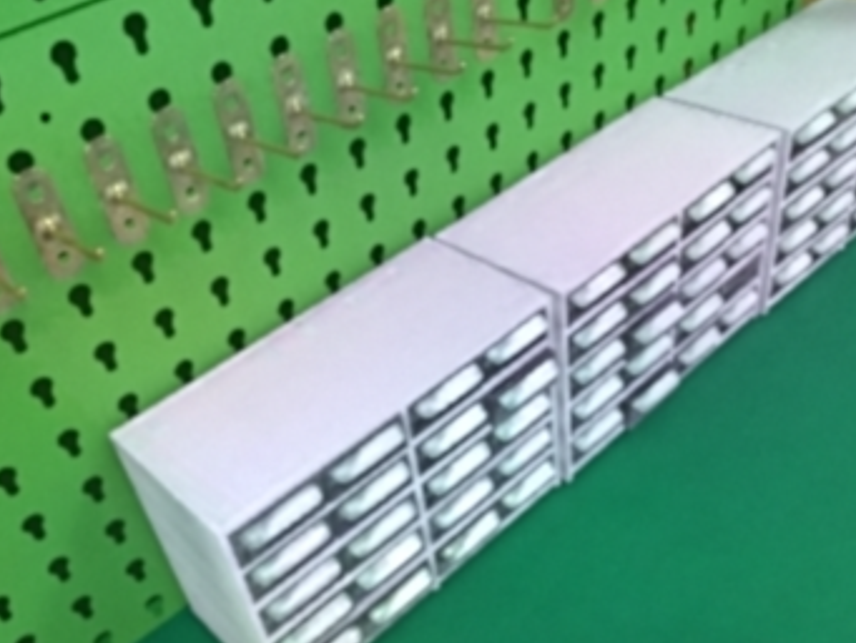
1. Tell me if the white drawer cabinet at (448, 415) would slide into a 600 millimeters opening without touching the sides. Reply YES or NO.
YES.
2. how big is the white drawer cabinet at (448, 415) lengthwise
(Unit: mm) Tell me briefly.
around 360 millimeters
